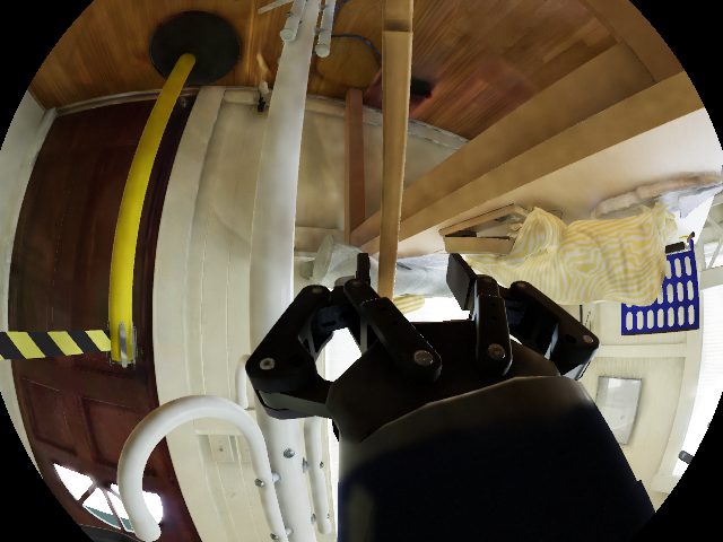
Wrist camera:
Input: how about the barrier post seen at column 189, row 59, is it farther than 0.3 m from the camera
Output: yes
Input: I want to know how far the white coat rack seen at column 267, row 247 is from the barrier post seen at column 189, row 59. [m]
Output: 0.898
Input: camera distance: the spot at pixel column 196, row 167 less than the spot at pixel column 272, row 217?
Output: no
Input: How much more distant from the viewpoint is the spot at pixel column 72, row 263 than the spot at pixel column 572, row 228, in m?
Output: 0.272
